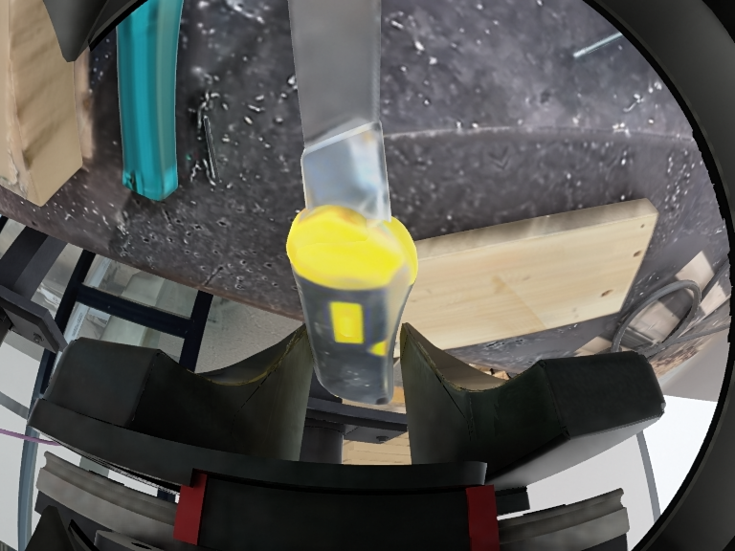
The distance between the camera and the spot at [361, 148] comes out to 7.7 centimetres.
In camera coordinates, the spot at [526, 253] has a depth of 17.3 centimetres.
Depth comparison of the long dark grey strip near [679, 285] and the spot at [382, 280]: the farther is the long dark grey strip near [679, 285].
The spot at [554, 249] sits 17.0 centimetres from the camera.
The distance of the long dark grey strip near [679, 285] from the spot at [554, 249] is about 17.5 centimetres.
